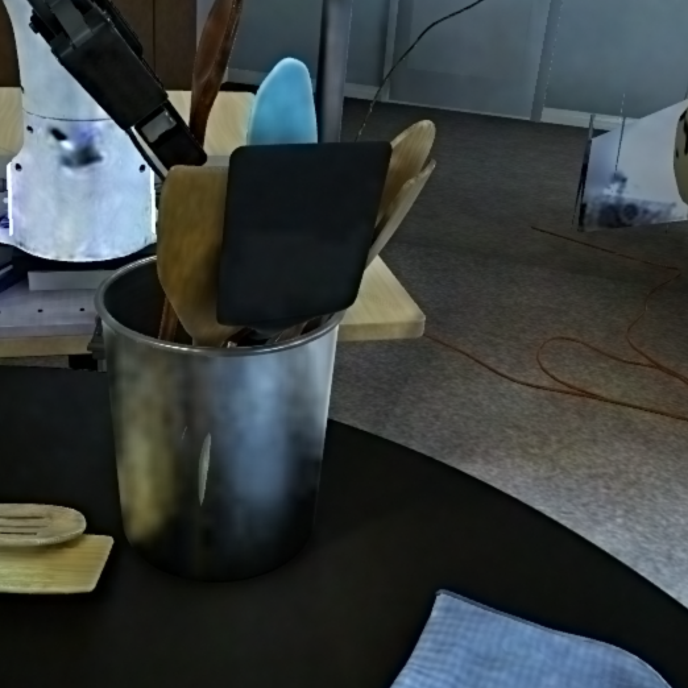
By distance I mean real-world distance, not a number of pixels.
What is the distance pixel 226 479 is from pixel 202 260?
153mm

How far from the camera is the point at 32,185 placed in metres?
0.837

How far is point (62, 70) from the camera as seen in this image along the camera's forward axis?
77.7cm

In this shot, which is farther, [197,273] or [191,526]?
[191,526]

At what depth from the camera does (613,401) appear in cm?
226.6

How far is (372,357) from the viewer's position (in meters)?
2.383

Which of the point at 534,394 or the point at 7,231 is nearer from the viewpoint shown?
the point at 7,231

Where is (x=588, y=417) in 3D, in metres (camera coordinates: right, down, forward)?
(0.613, 0.182, 2.200)

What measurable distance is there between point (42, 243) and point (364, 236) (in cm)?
55.9

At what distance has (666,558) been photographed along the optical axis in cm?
174.6

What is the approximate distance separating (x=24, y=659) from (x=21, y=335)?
41.8cm

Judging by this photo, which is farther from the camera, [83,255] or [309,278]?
[83,255]

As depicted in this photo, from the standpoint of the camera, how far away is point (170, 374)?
1.452 feet

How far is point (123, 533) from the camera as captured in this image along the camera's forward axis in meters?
0.544

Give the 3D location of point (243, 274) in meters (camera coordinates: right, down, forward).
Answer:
(-0.044, -0.031, 0.374)

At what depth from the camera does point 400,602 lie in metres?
0.513

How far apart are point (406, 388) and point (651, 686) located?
1812mm
